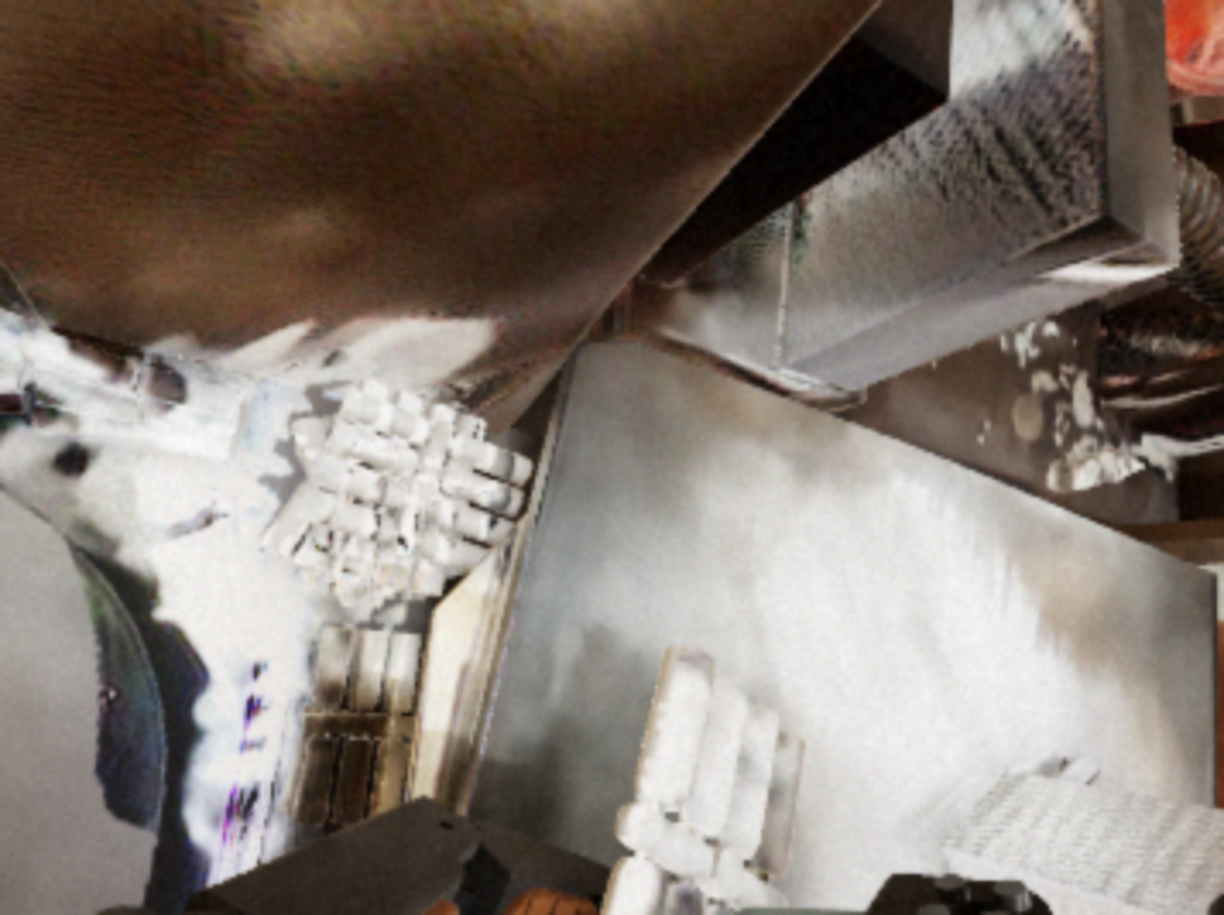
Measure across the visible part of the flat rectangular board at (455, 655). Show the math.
Physical span: about 1.7 cm
Opposite edges: (425, 648), (489, 663)
Apparent span = sqrt((489 - 425)^2 + (663 - 648)^2) = 66 px
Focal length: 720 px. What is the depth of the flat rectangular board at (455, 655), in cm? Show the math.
Depth = focal length * physical span / apparent span = 720 * 1.7 / 66 = 18.5 cm
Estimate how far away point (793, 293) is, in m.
0.233
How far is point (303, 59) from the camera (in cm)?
11.3
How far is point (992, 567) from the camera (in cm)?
25.9
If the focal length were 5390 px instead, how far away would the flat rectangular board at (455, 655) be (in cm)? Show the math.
Depth = focal length * physical span / apparent span = 5390 * 1.7 / 66 = 138.8 cm
